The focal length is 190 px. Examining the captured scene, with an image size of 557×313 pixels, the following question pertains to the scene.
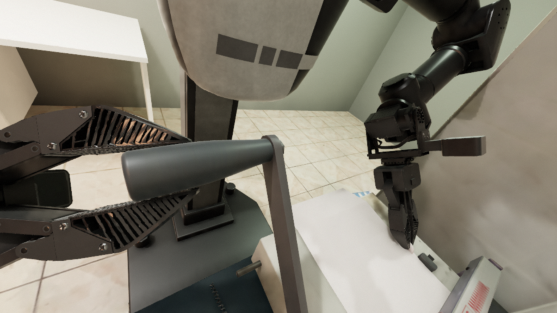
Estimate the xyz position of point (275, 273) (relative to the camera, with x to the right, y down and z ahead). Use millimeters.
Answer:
(-5, 178, 288)

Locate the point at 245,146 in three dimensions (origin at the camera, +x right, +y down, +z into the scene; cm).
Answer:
(-2.4, -0.7, 13.7)

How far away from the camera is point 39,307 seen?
0.74 meters

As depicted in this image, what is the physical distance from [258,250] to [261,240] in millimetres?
25

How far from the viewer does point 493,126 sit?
0.51 m

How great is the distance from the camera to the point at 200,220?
2.793 ft

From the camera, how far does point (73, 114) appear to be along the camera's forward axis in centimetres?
11.1

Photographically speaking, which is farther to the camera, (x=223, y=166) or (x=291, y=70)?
(x=291, y=70)

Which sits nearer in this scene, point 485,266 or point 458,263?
point 485,266

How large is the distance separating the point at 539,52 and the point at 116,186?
1.85 meters

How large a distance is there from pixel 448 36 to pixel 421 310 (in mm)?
597

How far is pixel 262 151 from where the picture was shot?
0.14 m

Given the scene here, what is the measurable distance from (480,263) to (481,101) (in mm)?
431

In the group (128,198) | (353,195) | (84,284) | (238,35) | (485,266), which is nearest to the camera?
(238,35)

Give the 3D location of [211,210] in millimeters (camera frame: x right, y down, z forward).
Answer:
(-296, 238, 843)

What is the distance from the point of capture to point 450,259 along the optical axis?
2.032 ft

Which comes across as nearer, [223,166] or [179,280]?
[223,166]

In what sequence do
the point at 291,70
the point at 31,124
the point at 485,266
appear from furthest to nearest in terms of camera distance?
the point at 485,266, the point at 291,70, the point at 31,124

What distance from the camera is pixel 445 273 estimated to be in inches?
14.79

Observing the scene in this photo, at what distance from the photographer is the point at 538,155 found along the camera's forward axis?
0.45 metres

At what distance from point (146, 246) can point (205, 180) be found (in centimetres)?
86.0

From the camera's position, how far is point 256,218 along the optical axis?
3.242ft

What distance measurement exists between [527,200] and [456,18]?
0.48 meters
